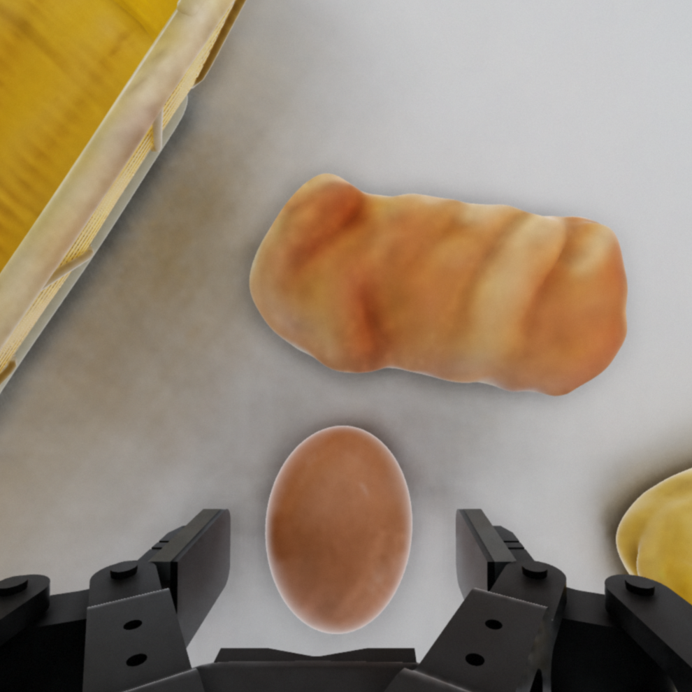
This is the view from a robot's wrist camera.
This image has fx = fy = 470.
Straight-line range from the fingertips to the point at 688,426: 0.128 metres.
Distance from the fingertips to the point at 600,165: 0.156 metres.
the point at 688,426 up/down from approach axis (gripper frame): Up 0.030 metres.
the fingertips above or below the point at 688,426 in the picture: Below.
